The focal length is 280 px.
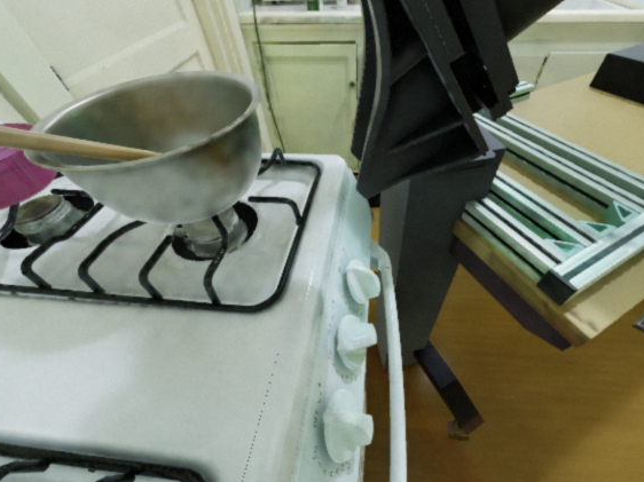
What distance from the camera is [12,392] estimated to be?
9.20 inches

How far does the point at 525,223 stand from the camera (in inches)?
16.51

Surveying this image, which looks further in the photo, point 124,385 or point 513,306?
point 513,306

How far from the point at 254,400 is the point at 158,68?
3.975 ft

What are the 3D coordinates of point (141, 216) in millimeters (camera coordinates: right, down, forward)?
(-142, -20, 248)

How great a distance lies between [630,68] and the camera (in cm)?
63.6

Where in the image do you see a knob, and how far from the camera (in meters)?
[353,428], 0.214 meters

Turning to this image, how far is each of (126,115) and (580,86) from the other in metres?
1.13

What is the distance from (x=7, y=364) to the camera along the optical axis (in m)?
0.25

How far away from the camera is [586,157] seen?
1.529 ft

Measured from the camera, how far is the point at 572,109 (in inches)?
25.99

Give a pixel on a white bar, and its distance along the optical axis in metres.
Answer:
(398,439), 0.299 metres

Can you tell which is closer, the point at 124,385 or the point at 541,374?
the point at 124,385

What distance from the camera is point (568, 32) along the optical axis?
1.08 m

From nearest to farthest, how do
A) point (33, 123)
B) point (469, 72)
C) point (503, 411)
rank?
point (469, 72) < point (33, 123) < point (503, 411)

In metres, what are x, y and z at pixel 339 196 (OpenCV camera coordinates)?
(0.028, -0.056, 0.350)

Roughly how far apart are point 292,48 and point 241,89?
1.32m

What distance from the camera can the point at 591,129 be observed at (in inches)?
23.16

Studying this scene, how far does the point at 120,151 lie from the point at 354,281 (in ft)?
0.76
